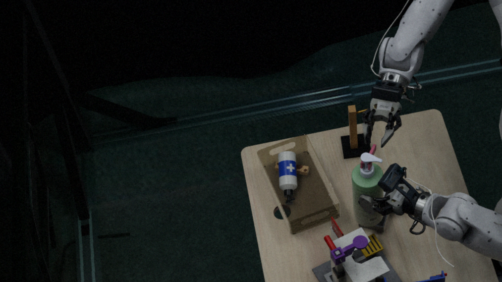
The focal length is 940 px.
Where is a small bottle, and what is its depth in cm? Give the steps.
Pixel: (286, 178)
Opposite edges: (286, 151), (289, 204)
Apparent size = √((289 − 286)² + (204 − 151)²) = 53 px
Physical size ≈ 15.2 cm
Depth = focal length × physical size / apparent size = 940 × 15.2 / 53 = 269.6 cm
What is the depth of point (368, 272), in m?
2.235
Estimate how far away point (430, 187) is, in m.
2.604
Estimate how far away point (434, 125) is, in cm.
271.1
